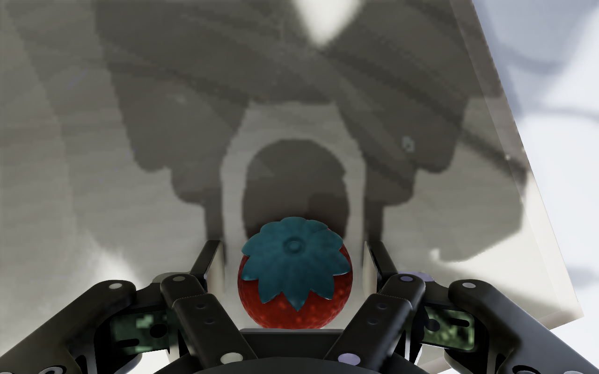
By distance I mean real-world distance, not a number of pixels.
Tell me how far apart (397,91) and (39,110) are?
14.2cm

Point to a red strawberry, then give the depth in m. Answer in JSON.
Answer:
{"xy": [283, 259], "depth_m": 0.167}

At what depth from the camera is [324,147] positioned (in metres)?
0.194

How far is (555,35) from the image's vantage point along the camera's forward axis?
9.20 inches

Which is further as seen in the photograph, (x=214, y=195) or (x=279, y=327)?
(x=214, y=195)

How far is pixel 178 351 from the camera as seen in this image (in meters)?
0.132

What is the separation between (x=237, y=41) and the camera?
0.605ft

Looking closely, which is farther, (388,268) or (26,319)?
(26,319)

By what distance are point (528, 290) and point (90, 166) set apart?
19.3 cm

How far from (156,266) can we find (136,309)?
61mm

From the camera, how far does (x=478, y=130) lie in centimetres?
19.2

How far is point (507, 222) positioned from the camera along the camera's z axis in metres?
0.201

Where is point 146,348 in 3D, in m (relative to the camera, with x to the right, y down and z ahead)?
(-0.048, 0.051, 0.150)

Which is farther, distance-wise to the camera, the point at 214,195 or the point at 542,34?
the point at 542,34

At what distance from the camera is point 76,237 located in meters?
0.204

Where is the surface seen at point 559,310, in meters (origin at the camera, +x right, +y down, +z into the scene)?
(0.115, 0.054, 0.211)

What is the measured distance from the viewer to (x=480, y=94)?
0.619 feet

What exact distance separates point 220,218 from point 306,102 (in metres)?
0.060
